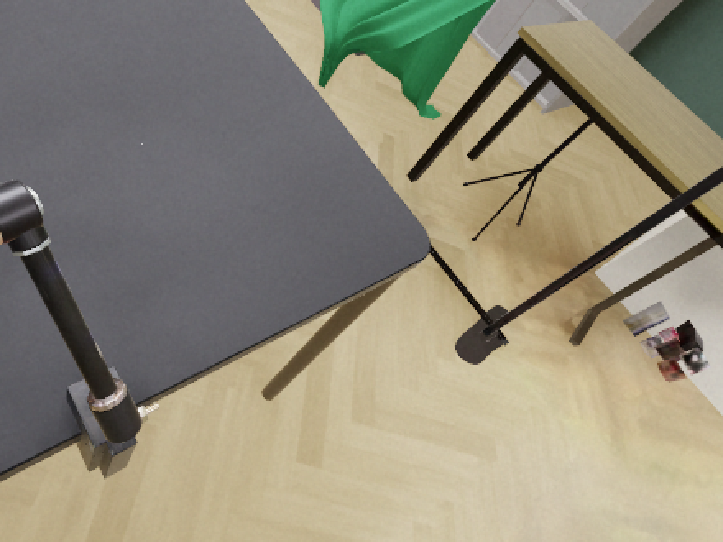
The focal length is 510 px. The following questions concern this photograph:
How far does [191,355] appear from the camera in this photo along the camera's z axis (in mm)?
549

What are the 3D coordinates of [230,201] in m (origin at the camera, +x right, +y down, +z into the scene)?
(-0.185, -0.098, 0.687)

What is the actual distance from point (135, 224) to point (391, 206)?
410 millimetres

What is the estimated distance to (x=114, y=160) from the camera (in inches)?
24.81

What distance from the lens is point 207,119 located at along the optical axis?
74.8 centimetres

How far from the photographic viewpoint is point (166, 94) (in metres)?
0.735

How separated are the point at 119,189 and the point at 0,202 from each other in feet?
1.105

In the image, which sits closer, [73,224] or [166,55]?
[73,224]

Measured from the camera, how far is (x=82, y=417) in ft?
1.425

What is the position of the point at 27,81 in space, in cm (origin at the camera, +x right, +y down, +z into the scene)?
(-45.9, -26.0, 62.8)

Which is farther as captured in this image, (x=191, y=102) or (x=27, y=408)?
(x=191, y=102)

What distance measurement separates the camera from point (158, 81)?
741 mm

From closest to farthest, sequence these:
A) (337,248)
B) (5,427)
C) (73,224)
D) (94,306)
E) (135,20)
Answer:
(5,427)
(94,306)
(73,224)
(337,248)
(135,20)

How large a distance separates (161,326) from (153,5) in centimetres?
61.5

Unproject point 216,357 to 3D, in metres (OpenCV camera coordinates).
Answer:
(-0.167, 0.098, 0.562)

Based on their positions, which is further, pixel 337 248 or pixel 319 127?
pixel 319 127

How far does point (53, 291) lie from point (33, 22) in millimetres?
588

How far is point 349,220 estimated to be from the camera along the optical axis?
2.542 ft

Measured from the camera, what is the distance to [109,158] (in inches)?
24.72

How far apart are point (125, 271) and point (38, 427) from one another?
18.9 cm

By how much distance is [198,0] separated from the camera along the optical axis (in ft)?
2.933

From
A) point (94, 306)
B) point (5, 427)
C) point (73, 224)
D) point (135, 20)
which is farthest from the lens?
point (135, 20)
